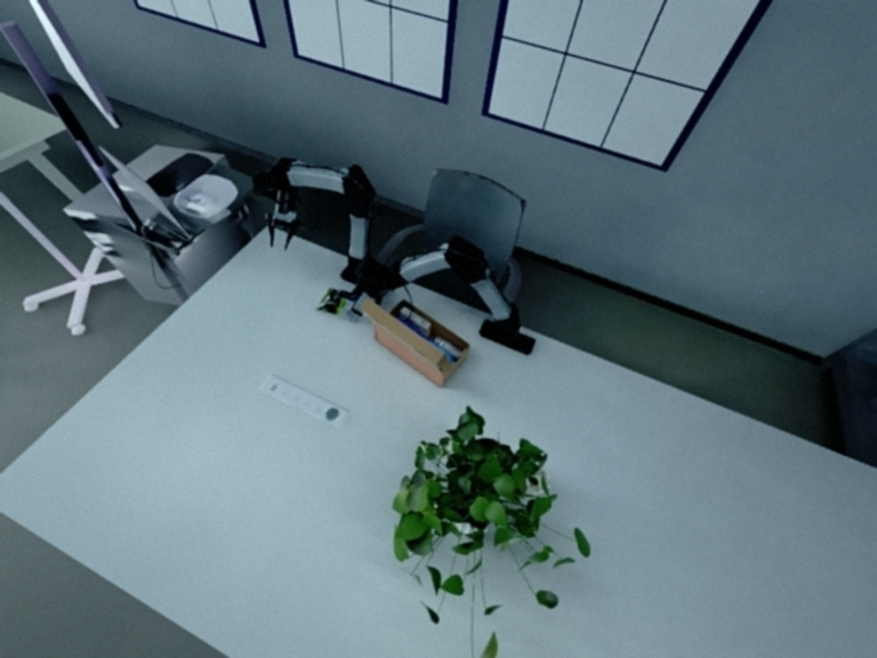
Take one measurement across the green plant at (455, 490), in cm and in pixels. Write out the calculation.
Real size ≈ 36.5 cm
Edges: (399, 488), (557, 495)
Apparent size = √((557 - 399)² + (495 - 488)²) = 158 px
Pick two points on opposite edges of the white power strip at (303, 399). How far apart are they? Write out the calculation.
Real size ≈ 29.5 cm
Edges: (264, 381), (344, 419)
Apparent size = √((344 - 264)² + (419 - 381)²) = 89 px
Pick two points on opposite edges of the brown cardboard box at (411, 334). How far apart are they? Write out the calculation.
Real size ≈ 37.3 cm
Edges: (366, 300), (457, 368)
Apparent size = √((457 - 366)² + (368 - 300)²) = 114 px
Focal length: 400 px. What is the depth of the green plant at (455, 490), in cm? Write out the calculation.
Distance from the camera = focal length × real size / apparent size = 400 × 36.5 / 158 = 92.4 cm
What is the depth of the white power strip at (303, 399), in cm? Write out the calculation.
Distance from the camera = focal length × real size / apparent size = 400 × 29.5 / 89 = 132.6 cm
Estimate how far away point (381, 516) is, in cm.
109.2
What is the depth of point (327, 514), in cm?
108.4
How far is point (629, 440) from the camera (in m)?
1.274
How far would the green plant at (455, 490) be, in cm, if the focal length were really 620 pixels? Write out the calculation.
Distance from the camera = focal length × real size / apparent size = 620 × 36.5 / 158 = 143.2 cm
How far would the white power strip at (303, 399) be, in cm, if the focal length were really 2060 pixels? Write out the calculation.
Distance from the camera = focal length × real size / apparent size = 2060 × 29.5 / 89 = 682.8 cm
